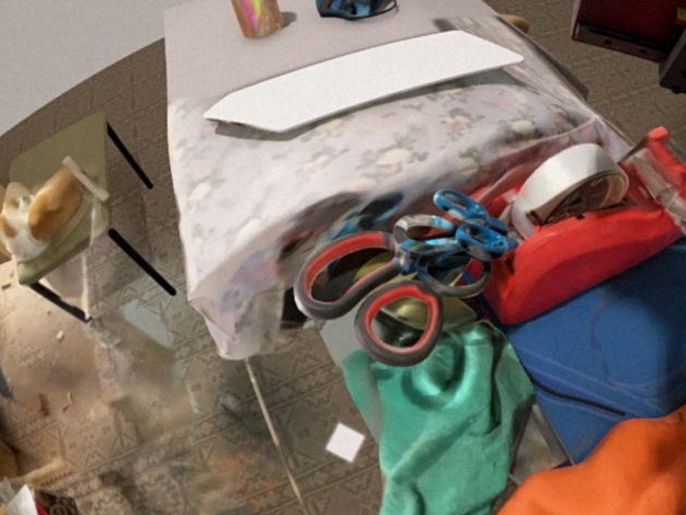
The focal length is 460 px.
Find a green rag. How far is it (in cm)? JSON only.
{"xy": [462, 386], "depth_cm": 28.5}
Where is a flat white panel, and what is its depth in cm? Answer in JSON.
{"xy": [349, 76], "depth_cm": 32.6}
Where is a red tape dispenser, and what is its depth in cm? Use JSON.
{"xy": [579, 220], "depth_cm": 27.5}
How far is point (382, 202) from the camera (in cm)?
29.0
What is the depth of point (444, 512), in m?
0.270
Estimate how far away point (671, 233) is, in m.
0.341
